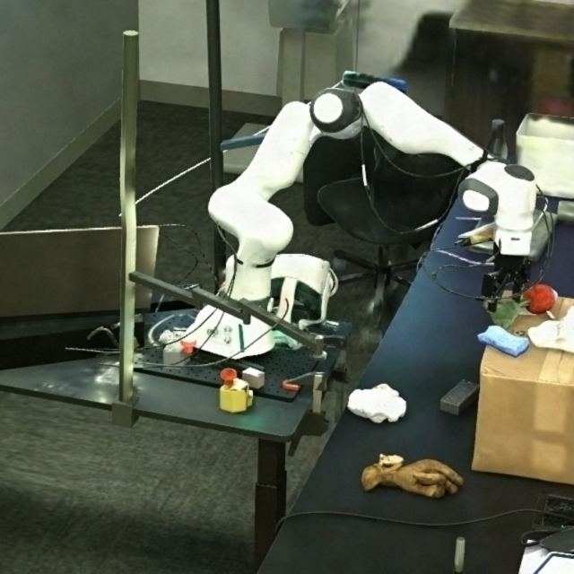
**Question:** How far back from the lens is the surface at column 180, row 473? Give it in feet. Reply in plain English.
**Answer:** Close to 18.1 feet.

**Question:** What is the depth value of the grey block @ column 449, row 403? Give it in feet. Reply in plain English.
**Answer:** 14.5 feet from the camera.

**Question:** please estimate depth for the yellow block @ column 238, row 396
Give it in feet. Reply in plain English.
**Answer:** Approximately 13.7 feet.

**Question:** Measure the straight-line distance from the yellow block @ column 238, row 396 to the surface at column 456, row 432. Give it in feet. Reply in plain English.
**Answer:** About 1.9 feet apart.

**Question:** Which is closer to where the photo was taken from, the brown toy animal @ column 387, row 477 or the surface at column 122, row 514? Reply in plain English.
**Answer:** It's the brown toy animal @ column 387, row 477.

**Question:** I want to know how far the blue sponge @ column 508, row 342 is from the camera. Give it in feet. Reply in plain English.
**Answer:** Its depth is about 13.6 feet.

**Question:** Find the depth of the crumpled white cloth @ column 374, row 400. Give it in feet. Reply in plain English.
**Answer:** It's 14.2 feet away.

